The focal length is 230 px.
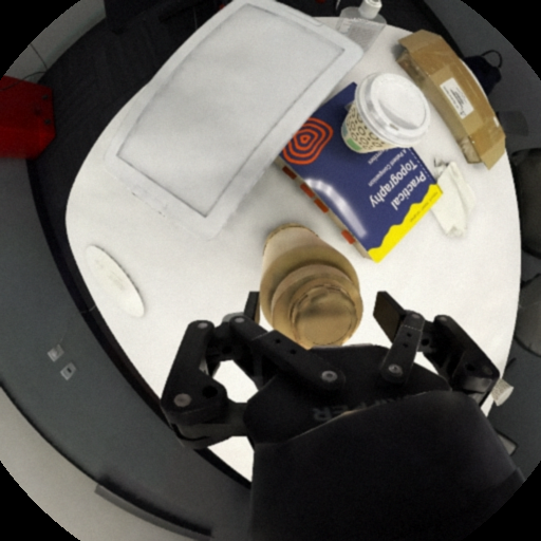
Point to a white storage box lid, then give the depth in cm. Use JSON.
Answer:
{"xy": [194, 99], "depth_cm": 20.8}

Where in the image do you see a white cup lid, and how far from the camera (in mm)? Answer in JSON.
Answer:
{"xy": [407, 126], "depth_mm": 165}

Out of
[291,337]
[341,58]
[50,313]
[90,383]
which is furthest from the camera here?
[90,383]

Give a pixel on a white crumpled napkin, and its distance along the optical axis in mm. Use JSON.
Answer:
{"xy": [459, 201], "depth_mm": 331}

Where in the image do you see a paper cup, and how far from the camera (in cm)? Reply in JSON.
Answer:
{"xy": [352, 136], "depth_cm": 24.6}

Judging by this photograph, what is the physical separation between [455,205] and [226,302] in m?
0.492

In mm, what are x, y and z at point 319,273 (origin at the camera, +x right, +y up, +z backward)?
(32, -2, -147)

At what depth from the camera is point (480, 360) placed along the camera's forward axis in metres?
0.066

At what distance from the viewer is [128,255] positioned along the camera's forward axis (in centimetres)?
38.6

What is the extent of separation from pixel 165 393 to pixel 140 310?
0.423 meters

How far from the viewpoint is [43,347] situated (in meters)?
0.792

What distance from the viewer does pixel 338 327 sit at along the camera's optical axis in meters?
0.130

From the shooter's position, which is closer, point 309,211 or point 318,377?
point 318,377

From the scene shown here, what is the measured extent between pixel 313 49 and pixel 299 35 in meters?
0.030

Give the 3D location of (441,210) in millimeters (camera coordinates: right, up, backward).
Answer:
(331, 116, -346)

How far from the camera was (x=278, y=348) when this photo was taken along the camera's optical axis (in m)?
0.085

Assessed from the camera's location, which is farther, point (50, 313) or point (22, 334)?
point (50, 313)

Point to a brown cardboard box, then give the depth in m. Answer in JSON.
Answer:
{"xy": [433, 72], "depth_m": 0.223}

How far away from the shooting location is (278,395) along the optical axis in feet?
0.229

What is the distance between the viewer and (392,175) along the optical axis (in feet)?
0.981

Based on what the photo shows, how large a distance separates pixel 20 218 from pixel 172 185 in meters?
1.621

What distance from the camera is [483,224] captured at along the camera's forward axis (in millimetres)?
354
